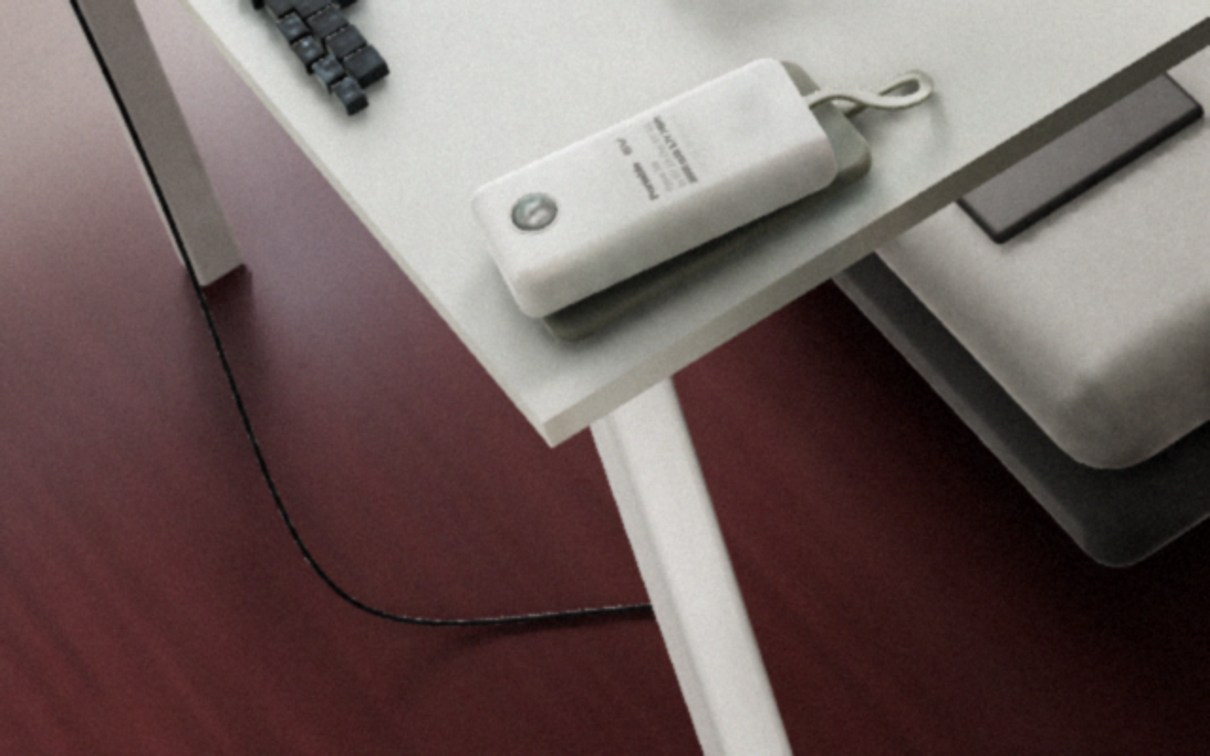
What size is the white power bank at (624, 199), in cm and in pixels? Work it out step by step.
Real size ≈ 15.1 cm
Edges: (493, 260), (812, 113)
Size in the image = √((812 - 493)² + (260 - 113)²) = 351 px
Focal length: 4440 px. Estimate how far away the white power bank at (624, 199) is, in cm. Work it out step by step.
Depth = focal length · real size / size in the image = 4440 · 15.1 / 351 = 191.0 cm
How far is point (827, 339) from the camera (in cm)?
282.1
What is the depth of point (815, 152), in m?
1.895
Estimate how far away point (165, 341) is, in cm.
293.5
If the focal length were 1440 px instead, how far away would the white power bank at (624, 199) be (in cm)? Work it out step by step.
Depth = focal length · real size / size in the image = 1440 · 15.1 / 351 = 61.9 cm
